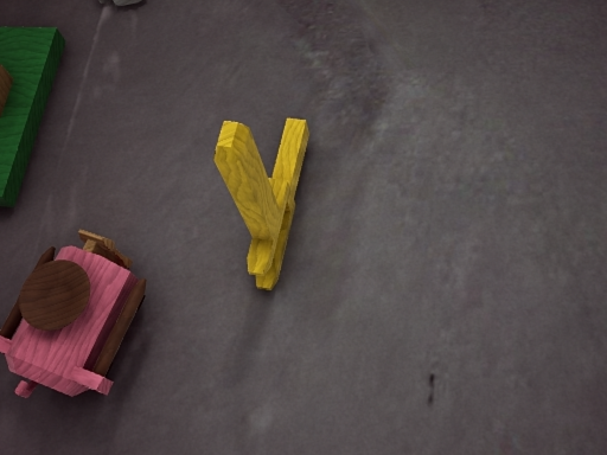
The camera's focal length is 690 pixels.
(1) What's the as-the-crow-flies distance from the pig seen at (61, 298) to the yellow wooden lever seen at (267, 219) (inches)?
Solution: The vector from the pig seen at (61, 298) to the yellow wooden lever seen at (267, 219) has a length of 4.4 in.
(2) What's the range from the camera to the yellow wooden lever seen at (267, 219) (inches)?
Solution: The camera sees the yellow wooden lever seen at (267, 219) at a depth of 14.0 in.
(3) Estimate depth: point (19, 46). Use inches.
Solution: From the lens, point (19, 46) is about 18.7 in away.
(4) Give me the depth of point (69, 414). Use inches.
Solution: The distance between the lens and point (69, 414) is 15.1 in.
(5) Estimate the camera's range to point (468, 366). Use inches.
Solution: The image puts point (468, 366) at a depth of 14.5 in.
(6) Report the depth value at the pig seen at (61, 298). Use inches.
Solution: Judging by eye, the pig seen at (61, 298) is 14.0 in from the camera.
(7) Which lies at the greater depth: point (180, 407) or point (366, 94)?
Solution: As for point (180, 407) and point (366, 94), the farther away is point (366, 94).
